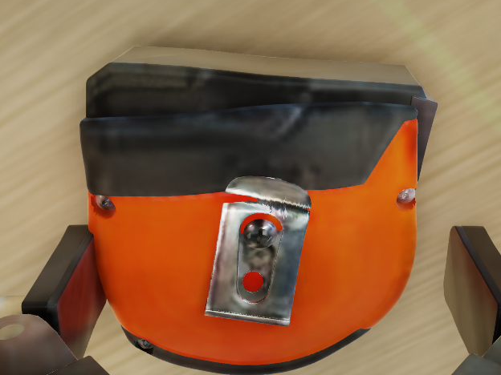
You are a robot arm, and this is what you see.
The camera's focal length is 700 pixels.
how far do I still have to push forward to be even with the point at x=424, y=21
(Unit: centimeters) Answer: Around 2.1 centimeters to go.
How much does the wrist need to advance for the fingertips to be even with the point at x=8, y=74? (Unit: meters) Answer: Roughly 0.020 meters.
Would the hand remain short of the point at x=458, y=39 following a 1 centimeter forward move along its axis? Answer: yes
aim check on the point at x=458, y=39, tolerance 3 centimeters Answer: no
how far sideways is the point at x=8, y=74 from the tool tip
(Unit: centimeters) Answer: It comes to 7.2 centimeters left.
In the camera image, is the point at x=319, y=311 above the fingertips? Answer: No.
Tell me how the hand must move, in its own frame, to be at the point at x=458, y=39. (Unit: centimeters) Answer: The gripper should go 4.8 centimeters right, 4.6 centimeters up and 2.0 centimeters forward.
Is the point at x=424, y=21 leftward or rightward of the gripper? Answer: For the point at x=424, y=21, it's right.
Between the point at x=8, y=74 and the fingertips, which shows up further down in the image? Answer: In the image, the fingertips appear further down.
